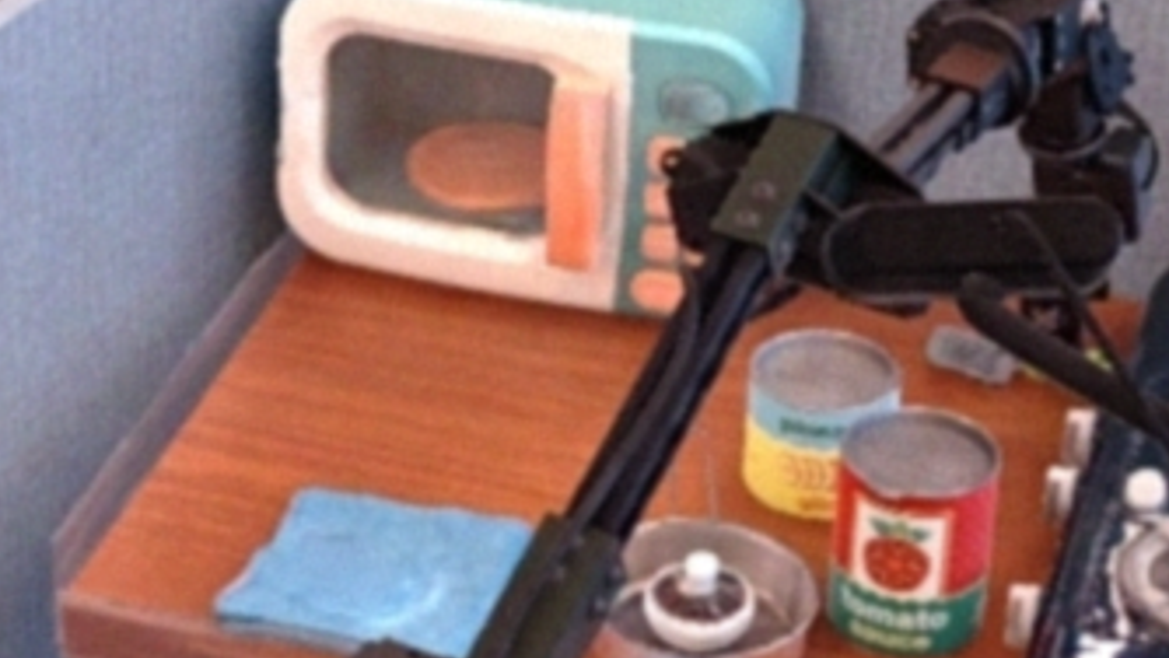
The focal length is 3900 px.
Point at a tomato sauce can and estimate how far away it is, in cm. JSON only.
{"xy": [915, 474], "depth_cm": 159.3}
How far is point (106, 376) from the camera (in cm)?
180.8
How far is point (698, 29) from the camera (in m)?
1.76
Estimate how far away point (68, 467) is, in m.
1.80
